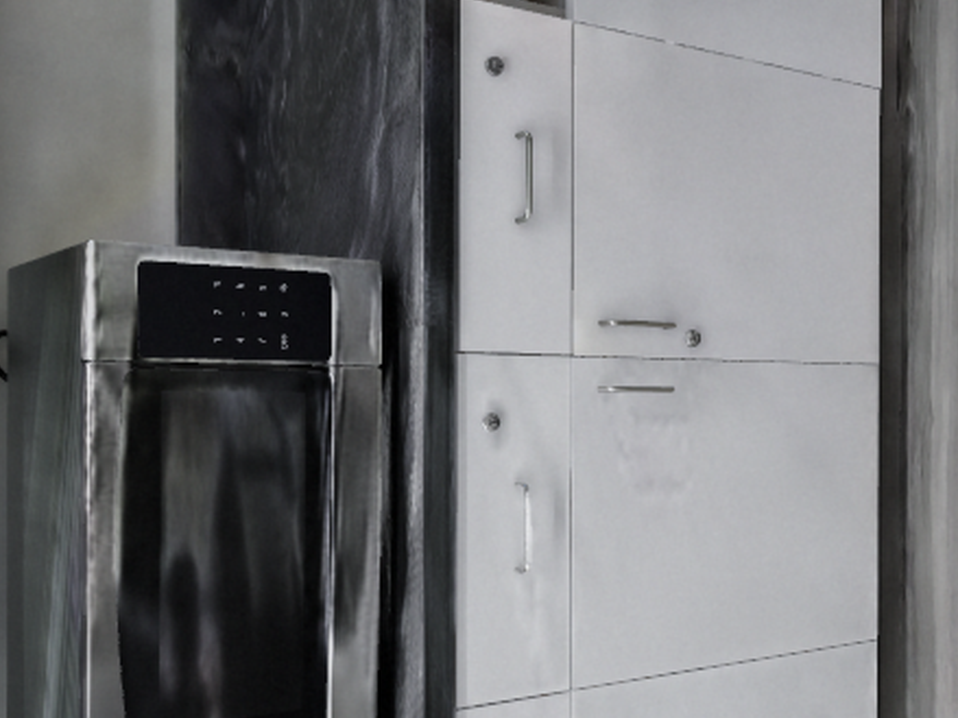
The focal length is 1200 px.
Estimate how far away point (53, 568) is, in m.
1.338
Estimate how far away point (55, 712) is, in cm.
133.2
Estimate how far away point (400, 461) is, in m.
1.405
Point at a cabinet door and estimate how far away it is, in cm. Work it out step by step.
Position in the image: (714, 267)
Endpoints: (722, 359), (728, 56)
Span in pixels = √((728 - 722)² + (359 - 56)²) = 303 px
True span ≈ 40.9 cm
Distance from the camera = focal length × true span / span in pixels = 1200 × 40.9 / 303 = 162.0 cm
